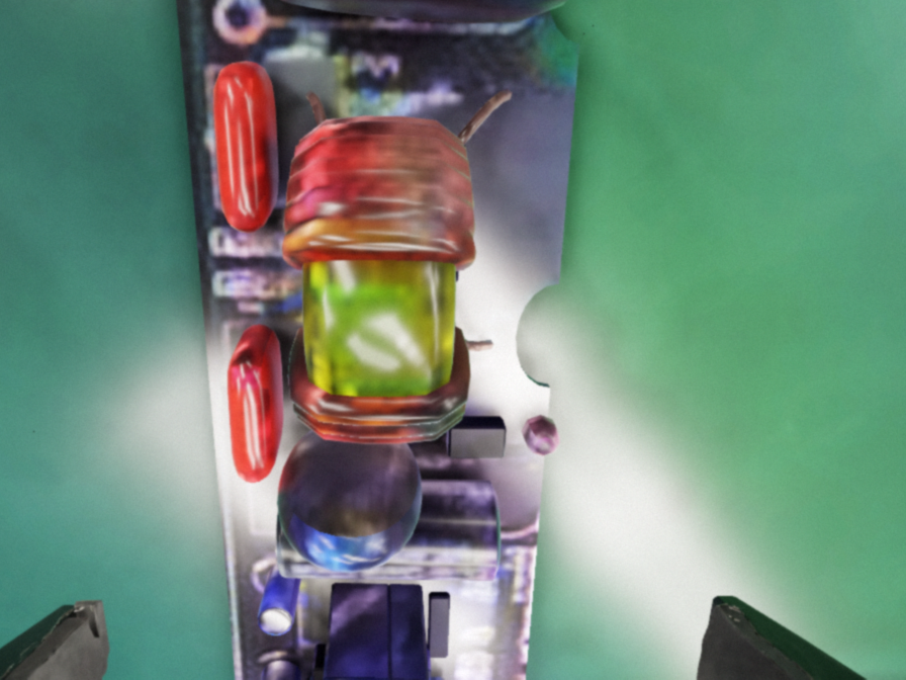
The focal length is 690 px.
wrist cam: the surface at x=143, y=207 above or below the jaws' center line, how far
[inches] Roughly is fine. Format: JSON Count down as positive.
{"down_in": -2}

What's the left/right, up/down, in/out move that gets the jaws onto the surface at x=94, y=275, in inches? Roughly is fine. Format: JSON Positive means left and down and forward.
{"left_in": 2, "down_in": -1, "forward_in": 2}

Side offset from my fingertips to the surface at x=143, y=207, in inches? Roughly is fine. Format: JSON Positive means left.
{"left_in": 2}

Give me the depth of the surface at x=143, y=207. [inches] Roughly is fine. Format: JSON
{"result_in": 5}

